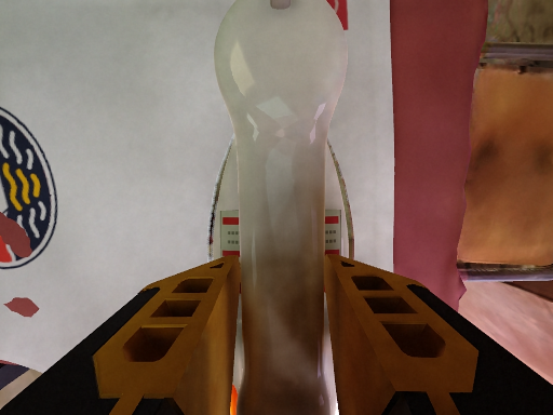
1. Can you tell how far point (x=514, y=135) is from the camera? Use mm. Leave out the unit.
261
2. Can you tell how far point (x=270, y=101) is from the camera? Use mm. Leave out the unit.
63
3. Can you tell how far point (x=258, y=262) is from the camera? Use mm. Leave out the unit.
70
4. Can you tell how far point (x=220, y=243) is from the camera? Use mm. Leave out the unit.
129
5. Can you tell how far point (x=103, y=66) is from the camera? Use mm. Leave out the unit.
227
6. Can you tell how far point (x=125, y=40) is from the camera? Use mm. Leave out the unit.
223
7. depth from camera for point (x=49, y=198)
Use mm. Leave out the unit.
243
